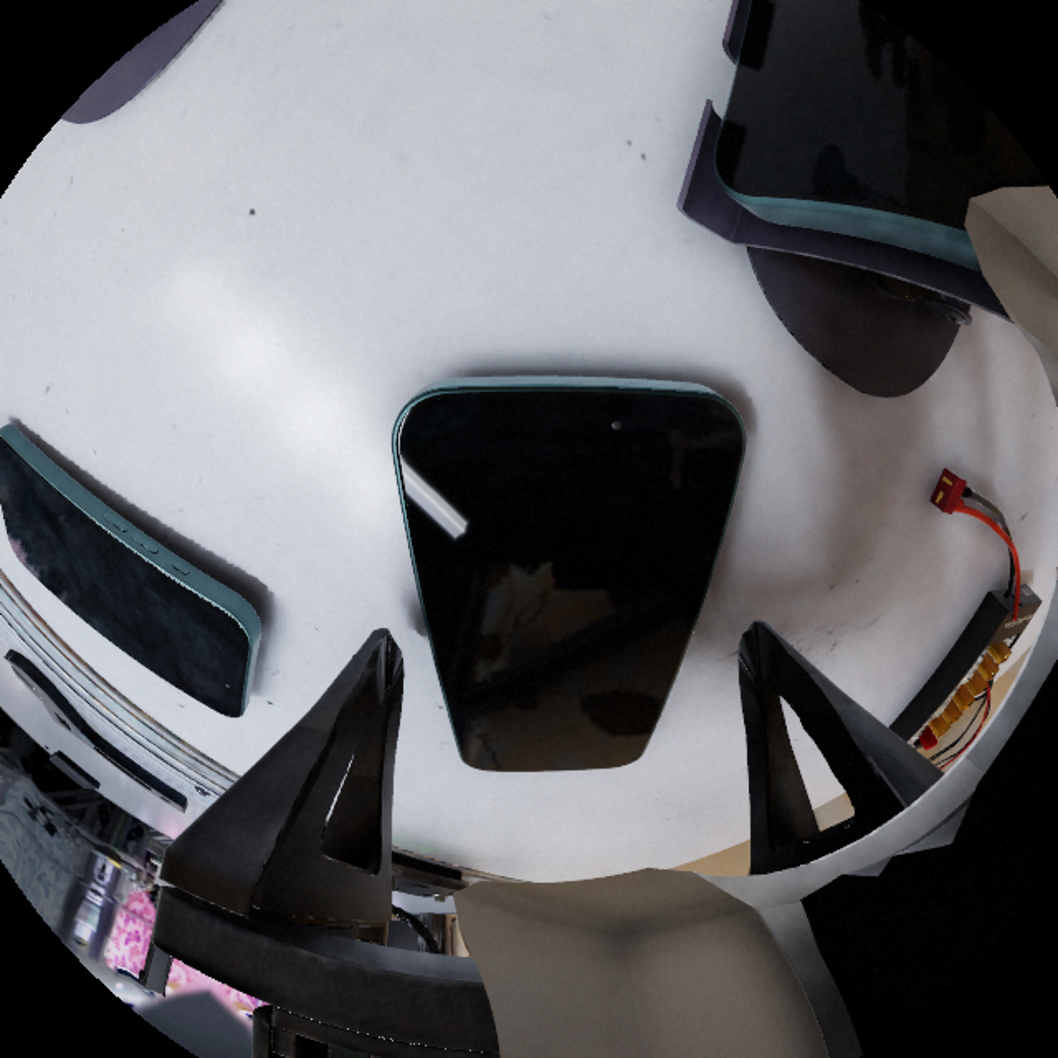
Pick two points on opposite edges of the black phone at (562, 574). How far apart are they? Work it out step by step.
Physical span: about 7.0 cm
Edges: (413, 574), (712, 574)
Span in the image = 712 - 413 = 299 px
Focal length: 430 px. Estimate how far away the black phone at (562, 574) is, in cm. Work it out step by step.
Depth = focal length * physical span / span in the image = 430 * 7.0 / 299 = 10.1 cm
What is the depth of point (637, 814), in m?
0.210
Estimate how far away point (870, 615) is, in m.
0.128
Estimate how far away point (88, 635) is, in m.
0.127
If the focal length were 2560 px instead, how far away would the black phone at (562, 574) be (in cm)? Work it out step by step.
Depth = focal length * physical span / span in the image = 2560 * 7.0 / 299 = 59.9 cm
